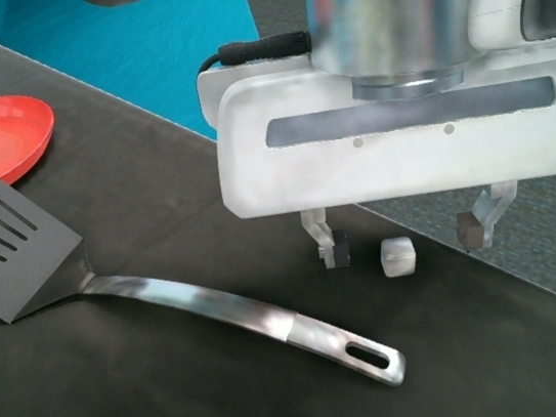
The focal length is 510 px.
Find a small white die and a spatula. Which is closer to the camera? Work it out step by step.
Small white die: pixel (391, 254), depth ≈ 30.8 cm
Spatula: pixel (22, 292), depth ≈ 35.0 cm
Compare the depths: 30.8 < 35.0
Answer: small white die
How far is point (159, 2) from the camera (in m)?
0.949
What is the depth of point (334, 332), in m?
0.280
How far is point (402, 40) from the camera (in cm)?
21.4
